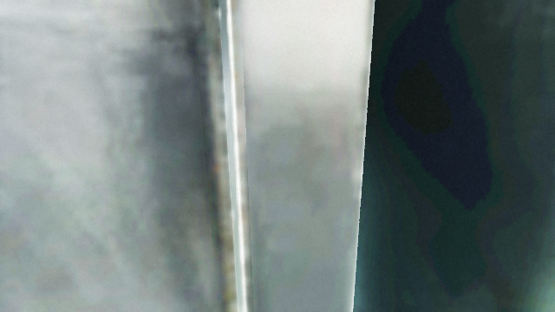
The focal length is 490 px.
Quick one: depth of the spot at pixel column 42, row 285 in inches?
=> 5.4
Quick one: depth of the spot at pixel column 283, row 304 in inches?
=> 3.6
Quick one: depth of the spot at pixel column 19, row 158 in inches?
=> 4.8
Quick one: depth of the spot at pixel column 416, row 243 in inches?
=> 6.3
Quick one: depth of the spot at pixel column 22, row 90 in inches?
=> 4.5
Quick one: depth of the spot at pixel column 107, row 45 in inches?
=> 4.4
